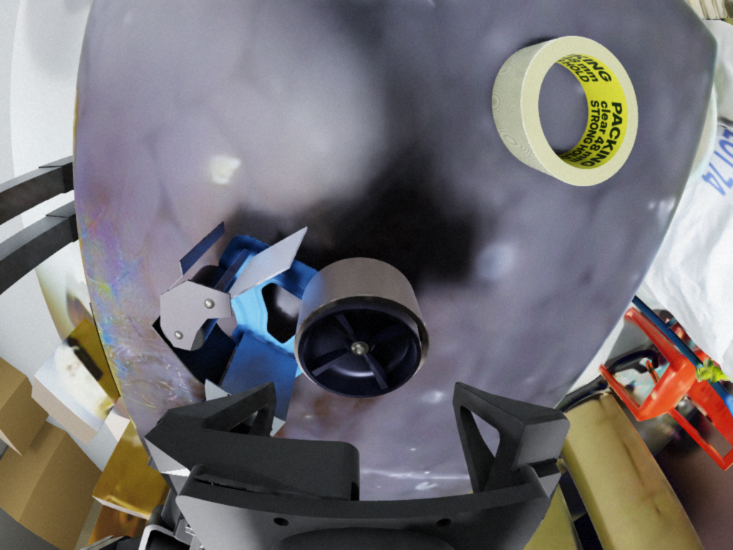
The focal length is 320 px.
Straight-line distance, pixel (634, 135) to the tape roll at (611, 87): 37 millimetres.
Given pixel (613, 262) and the tape roll at (611, 87), the farther one from the lens is pixel (613, 262).
Between pixel (177, 340) and pixel (452, 286), the one that comes first in depth is pixel (177, 340).
